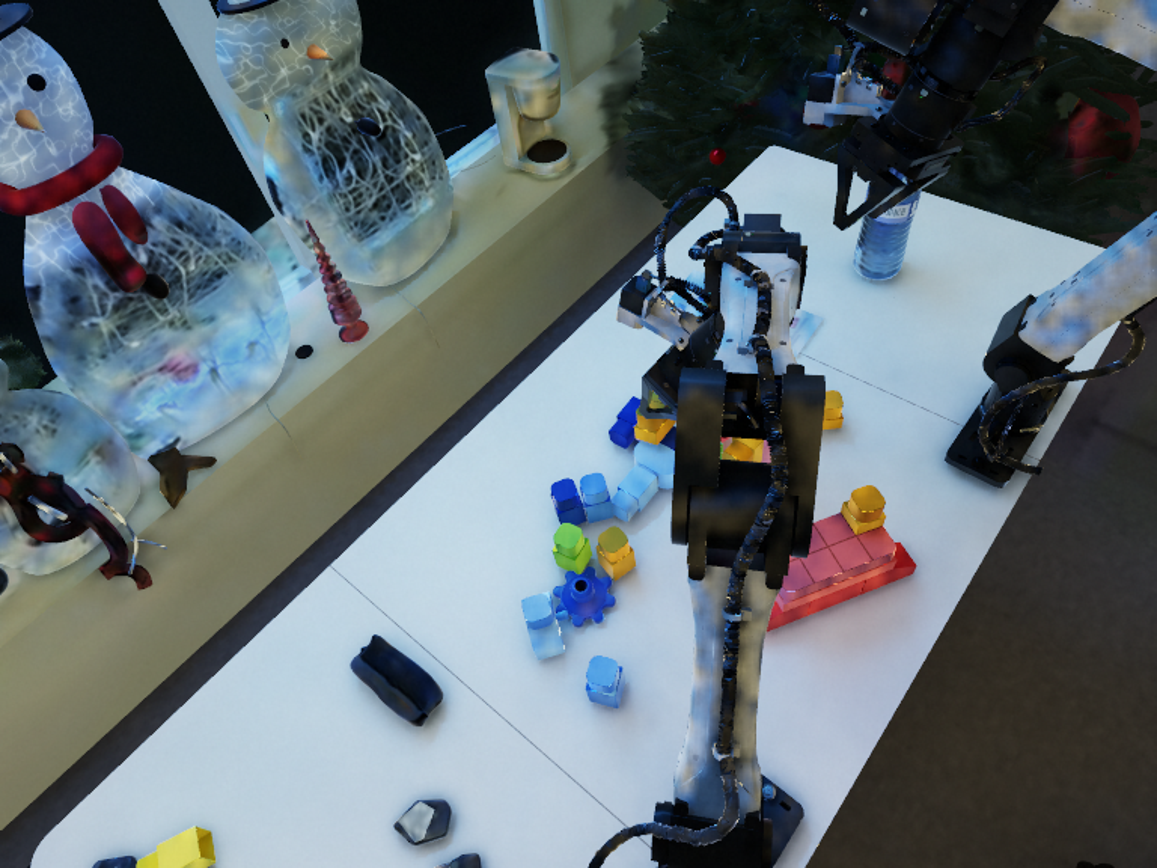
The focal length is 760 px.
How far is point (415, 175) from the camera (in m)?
1.681
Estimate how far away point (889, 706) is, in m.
0.733
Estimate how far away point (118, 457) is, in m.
1.429
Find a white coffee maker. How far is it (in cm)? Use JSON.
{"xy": [523, 134], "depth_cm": 195.4}
